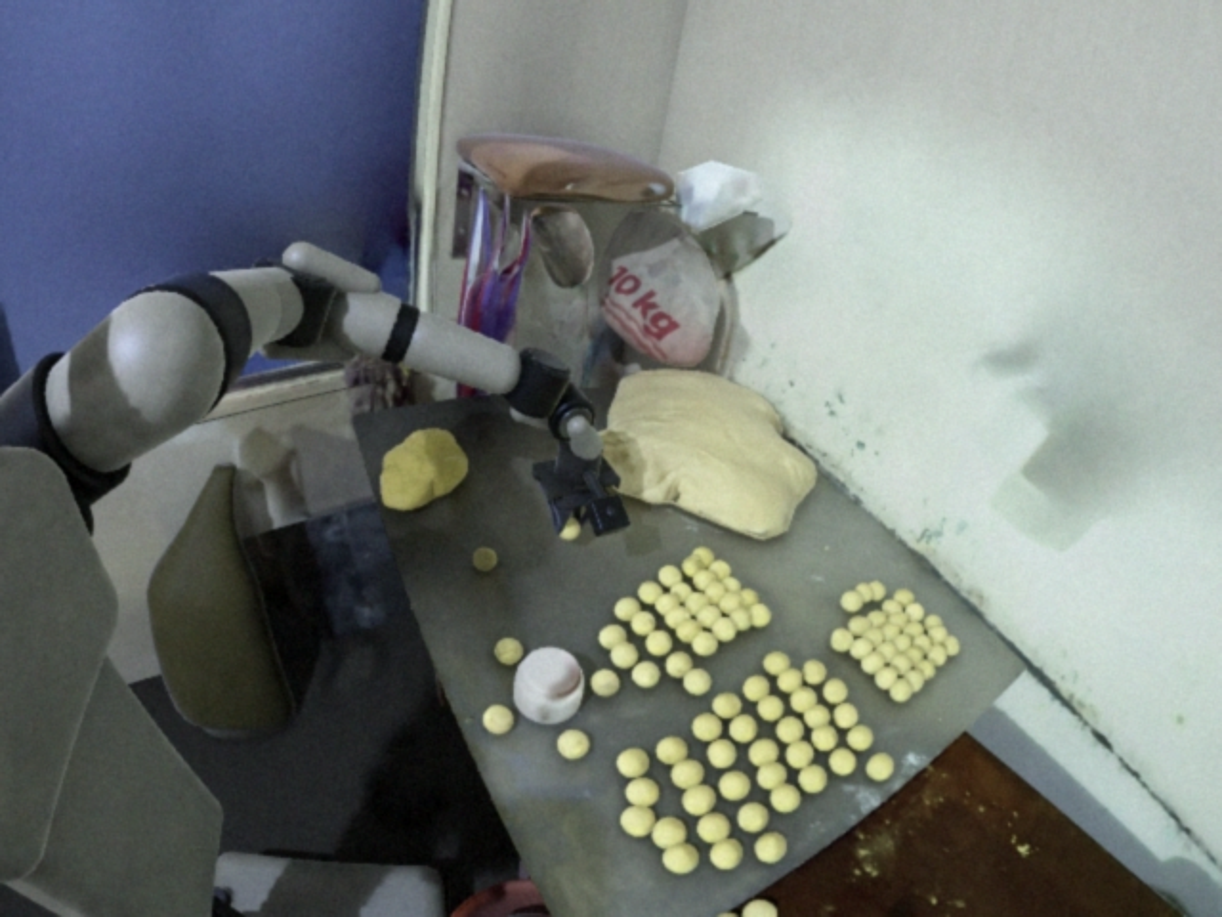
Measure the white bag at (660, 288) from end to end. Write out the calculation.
Physical size ≈ 26.7 cm
Edge pixels: (601, 259), (716, 316)
Apparent size = √((716 - 601)² + (316 - 259)²) = 128 px
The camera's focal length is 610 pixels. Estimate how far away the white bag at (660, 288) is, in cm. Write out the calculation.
Depth = focal length × physical size / apparent size = 610 × 26.7 / 128 = 127.2 cm
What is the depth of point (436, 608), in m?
0.74
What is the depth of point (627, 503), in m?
0.98
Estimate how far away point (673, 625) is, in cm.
76.5
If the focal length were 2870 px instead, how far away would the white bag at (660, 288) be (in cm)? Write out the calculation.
Depth = focal length × physical size / apparent size = 2870 × 26.7 / 128 = 598.7 cm
